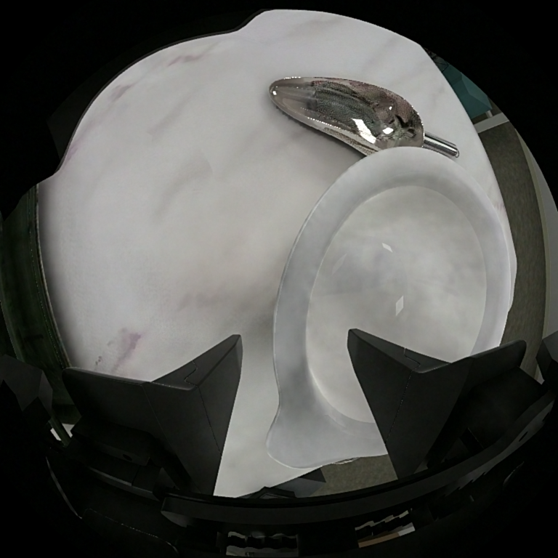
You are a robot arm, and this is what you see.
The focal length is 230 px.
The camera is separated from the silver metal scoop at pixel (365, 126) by 23cm.
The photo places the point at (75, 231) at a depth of 19cm.
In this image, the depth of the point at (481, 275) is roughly 16cm.
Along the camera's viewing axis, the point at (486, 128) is 84cm out.
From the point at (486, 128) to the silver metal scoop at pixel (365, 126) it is 159cm.
